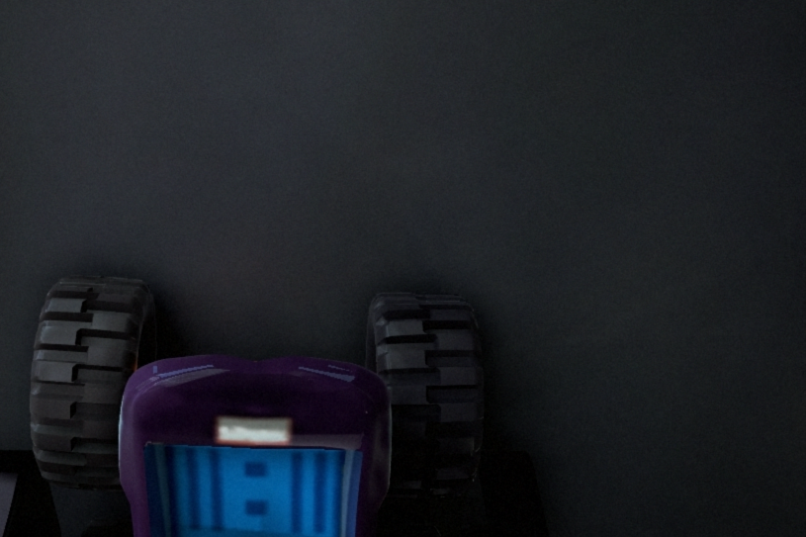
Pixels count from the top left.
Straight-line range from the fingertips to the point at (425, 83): 5.8 centimetres.
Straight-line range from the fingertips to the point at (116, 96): 5.5 centimetres.
